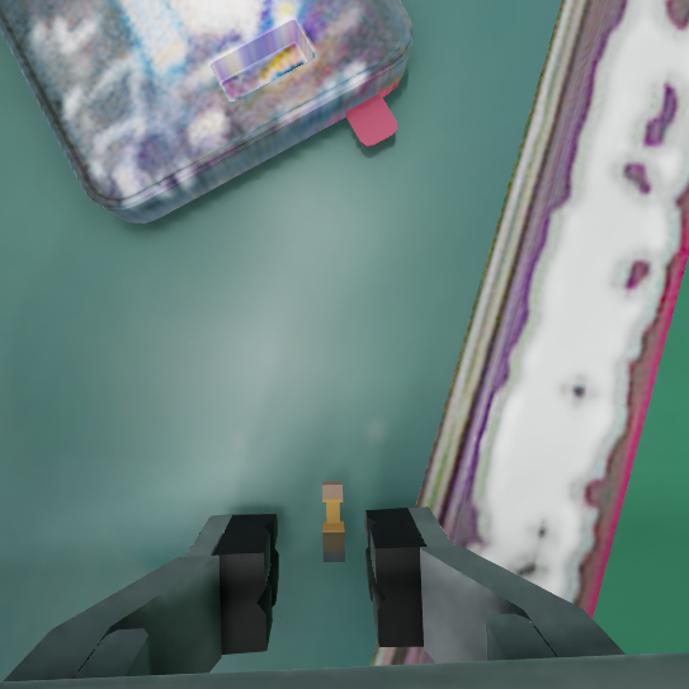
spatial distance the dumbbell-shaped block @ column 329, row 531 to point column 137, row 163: 0.10 metres
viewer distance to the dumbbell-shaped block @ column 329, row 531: 0.08 metres
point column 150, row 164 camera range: 0.07 metres
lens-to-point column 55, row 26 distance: 0.07 metres
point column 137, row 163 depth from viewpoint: 0.07 metres
